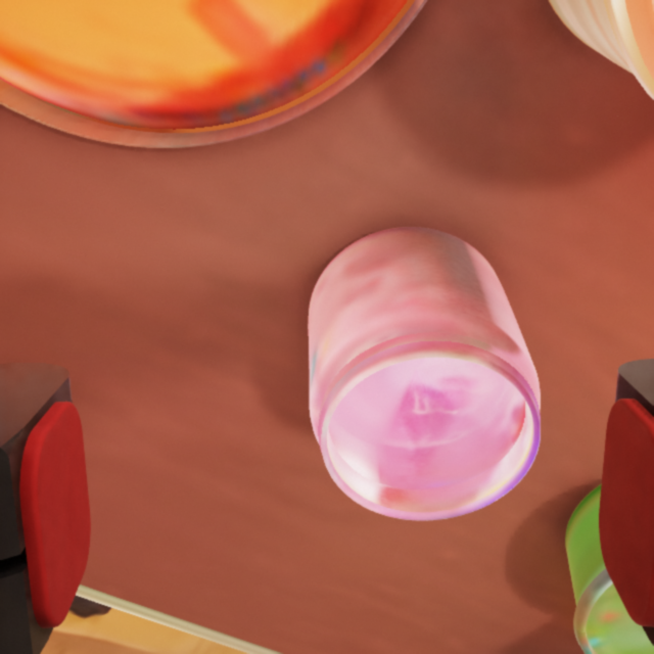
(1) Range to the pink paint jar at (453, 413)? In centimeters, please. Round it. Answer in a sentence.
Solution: The depth of the pink paint jar at (453, 413) is 30 centimeters.
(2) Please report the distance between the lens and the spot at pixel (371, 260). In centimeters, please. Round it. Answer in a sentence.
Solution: Seen from the camera, the spot at pixel (371, 260) lies at a depth of 28 centimeters.
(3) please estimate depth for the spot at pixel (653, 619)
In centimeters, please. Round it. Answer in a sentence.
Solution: The spot at pixel (653, 619) lies at roughly 11 centimeters from the camera.
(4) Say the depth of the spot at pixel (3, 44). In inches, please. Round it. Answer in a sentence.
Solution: The camera sees the spot at pixel (3, 44) at a depth of 10 inches.
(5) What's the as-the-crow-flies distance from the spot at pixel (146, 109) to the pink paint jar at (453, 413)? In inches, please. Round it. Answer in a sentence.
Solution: distance from the spot at pixel (146, 109) to the pink paint jar at (453, 413) is roughly 7 inches
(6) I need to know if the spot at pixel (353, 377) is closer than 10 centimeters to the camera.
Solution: no
